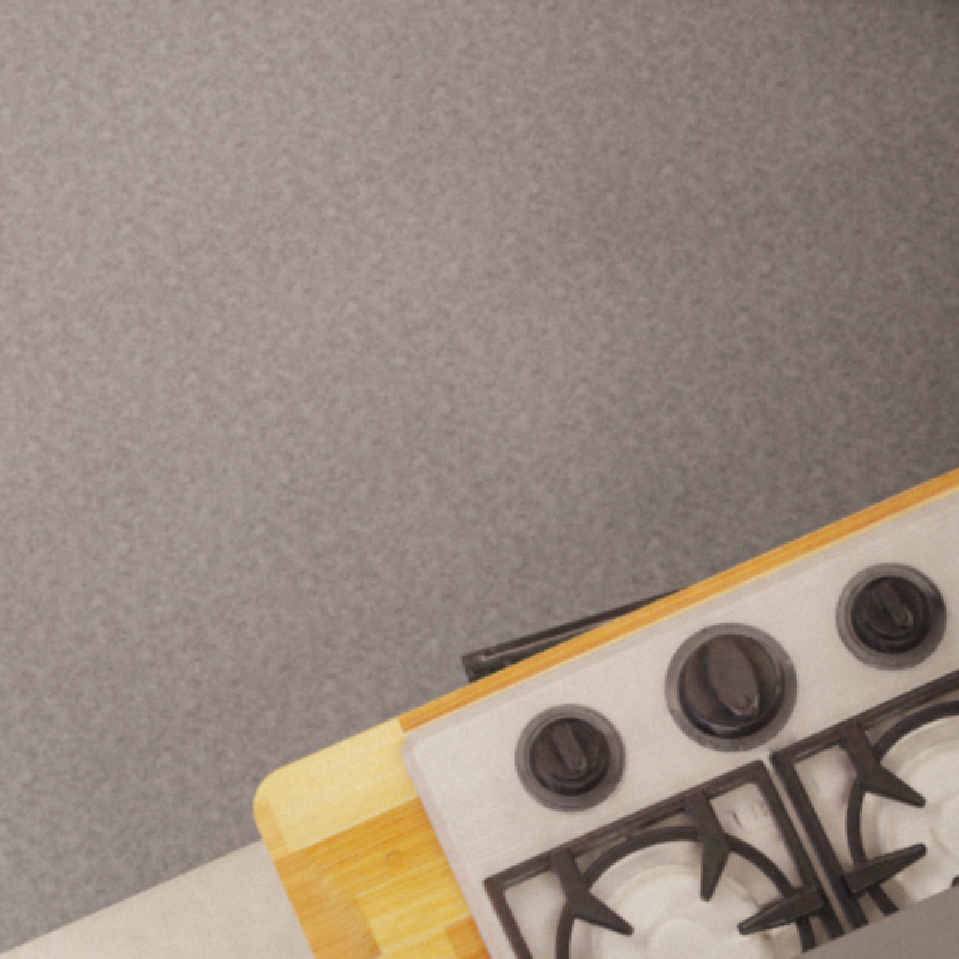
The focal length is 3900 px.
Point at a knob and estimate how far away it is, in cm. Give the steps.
Pixel: (719, 688)
Edges: (677, 686), (785, 686)
Apparent size = 785 - 677 = 108 px
Physical size ≈ 4.8 cm
Distance = focal length * physical size / apparent size = 3900 * 4.8 / 108 = 173.3 cm
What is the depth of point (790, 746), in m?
1.74
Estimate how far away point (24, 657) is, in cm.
235.3
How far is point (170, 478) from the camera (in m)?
2.38
